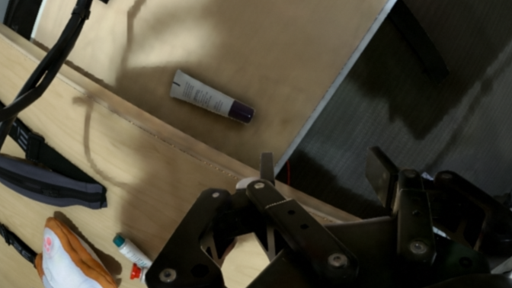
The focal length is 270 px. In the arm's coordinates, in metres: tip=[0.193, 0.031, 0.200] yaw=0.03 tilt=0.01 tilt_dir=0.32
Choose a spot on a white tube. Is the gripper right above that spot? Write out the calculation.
White tube: pixel (191, 91)
Where the gripper would land: (300, 116)
Error right in the image ≈ -0.100 m
Error up in the image ≈ 0.034 m
Image right, in the arm's axes = (cos(yaw), sin(yaw)) = (cos(0.03), sin(0.03)) = (1.000, 0.030)
Image up, in the arm's axes = (-sin(yaw), cos(yaw)) = (-0.030, 1.000)
Move = error right × image right + error up × image up = -0.100 × (1.000, 0.030) + 0.034 × (-0.030, 1.000) = (-0.101, 0.031) m
Goal = tip + move = (0.193, 0.031) + (-0.101, 0.031) = (0.092, 0.062) m
Length of the move = √((-0.101)² + 0.031²) = 0.106 m
Lined up (within 0.02 m)? 0.106 ≥ 0.02, so no
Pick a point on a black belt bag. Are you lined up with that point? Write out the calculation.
Black belt bag: pixel (58, 191)
Where the gripper would land: (300, 116)
Error right in the image ≈ -0.228 m
Error up in the image ≈ -0.030 m
Image right, in the arm's axes = (cos(yaw), sin(yaw)) = (cos(0.03), sin(0.03)) = (1.000, 0.030)
Image up, in the arm's axes = (-sin(yaw), cos(yaw)) = (-0.030, 1.000)
Move = error right × image right + error up × image up = -0.228 × (1.000, 0.030) + (-0.030) × (-0.030, 1.000) = (-0.227, -0.037) m
Goal = tip + move = (0.193, 0.031) + (-0.227, -0.037) = (-0.034, -0.006) m
Length of the move = √((-0.227)² + (-0.037)²) = 0.230 m
Lined up (within 0.02 m)? 0.230 ≥ 0.02, so no
